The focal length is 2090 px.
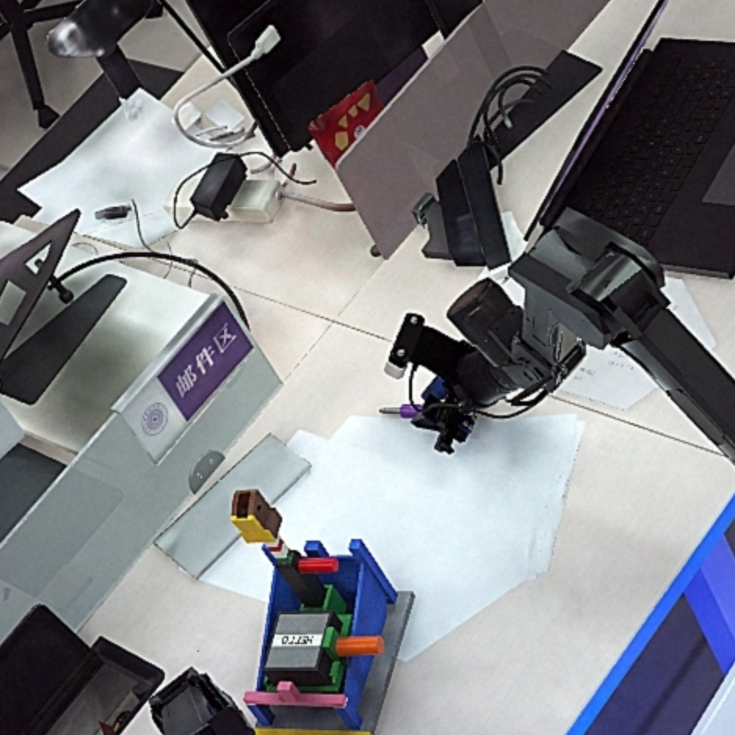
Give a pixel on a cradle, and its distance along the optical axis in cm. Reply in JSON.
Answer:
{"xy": [329, 637], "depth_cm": 204.9}

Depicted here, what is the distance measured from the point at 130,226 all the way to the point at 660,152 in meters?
0.740

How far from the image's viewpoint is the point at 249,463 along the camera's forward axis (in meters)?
2.384

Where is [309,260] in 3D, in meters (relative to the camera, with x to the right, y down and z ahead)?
(-0.072, -0.132, 2.588)

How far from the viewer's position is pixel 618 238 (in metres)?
1.872

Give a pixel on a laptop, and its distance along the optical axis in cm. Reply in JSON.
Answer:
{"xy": [688, 132], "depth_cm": 244.7}

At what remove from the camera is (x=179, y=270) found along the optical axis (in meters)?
2.677

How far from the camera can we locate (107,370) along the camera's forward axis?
8.286 feet

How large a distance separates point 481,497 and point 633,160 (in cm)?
48.5

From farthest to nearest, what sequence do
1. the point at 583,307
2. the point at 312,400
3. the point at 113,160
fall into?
the point at 113,160 → the point at 312,400 → the point at 583,307

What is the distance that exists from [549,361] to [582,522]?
0.605 ft

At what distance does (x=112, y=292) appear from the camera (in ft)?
8.583

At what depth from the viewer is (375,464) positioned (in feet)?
7.584

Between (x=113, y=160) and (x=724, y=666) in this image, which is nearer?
(x=724, y=666)

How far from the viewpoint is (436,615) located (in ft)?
7.010

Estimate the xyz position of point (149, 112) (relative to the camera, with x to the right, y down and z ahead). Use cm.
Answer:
(-30.6, -35.9, 293.7)

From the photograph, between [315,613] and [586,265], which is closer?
[586,265]

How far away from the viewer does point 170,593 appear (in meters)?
2.305

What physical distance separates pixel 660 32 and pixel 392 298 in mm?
496
